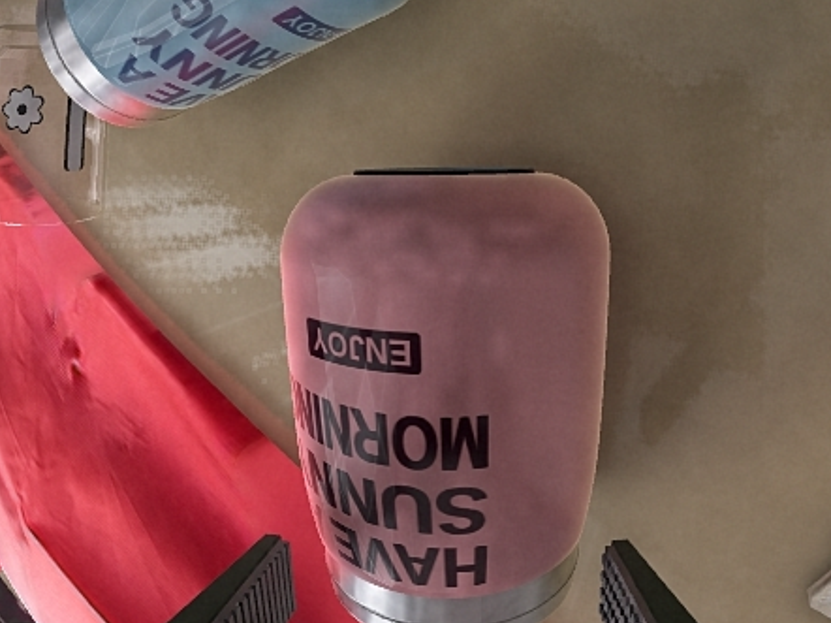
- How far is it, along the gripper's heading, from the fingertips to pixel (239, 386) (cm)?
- 8.8 cm more.
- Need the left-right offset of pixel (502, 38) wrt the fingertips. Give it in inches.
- About 0.7 in to the right.
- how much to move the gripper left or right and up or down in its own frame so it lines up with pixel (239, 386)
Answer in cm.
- The gripper should go 9.6 cm to the left and 3.7 cm up.
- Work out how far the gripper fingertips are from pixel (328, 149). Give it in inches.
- It measures 5.7 in.
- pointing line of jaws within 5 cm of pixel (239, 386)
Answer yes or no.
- no
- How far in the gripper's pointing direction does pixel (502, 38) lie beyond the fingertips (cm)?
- Estimated 1.4 cm.
